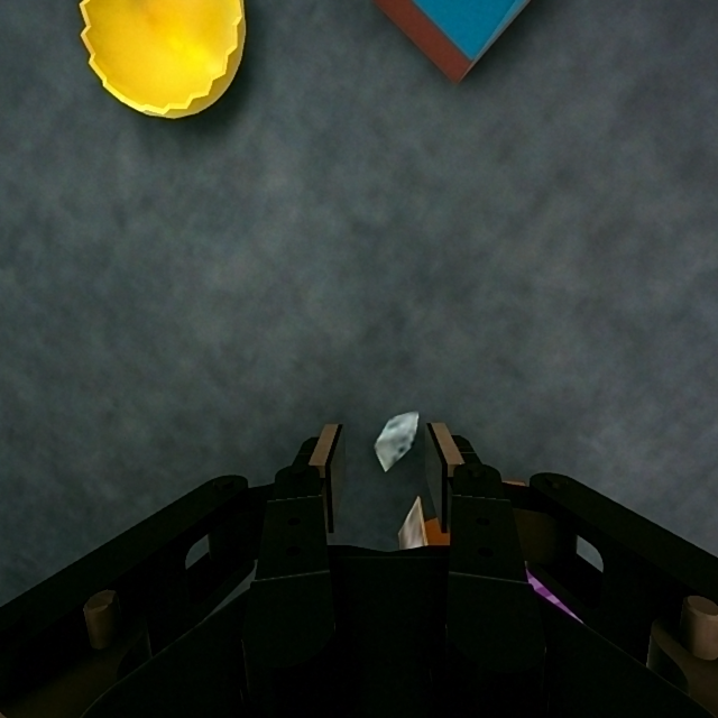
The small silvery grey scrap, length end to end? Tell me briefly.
Roughly 2.2 cm at its longest.
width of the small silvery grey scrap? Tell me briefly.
Somewhere near 1.4 cm.
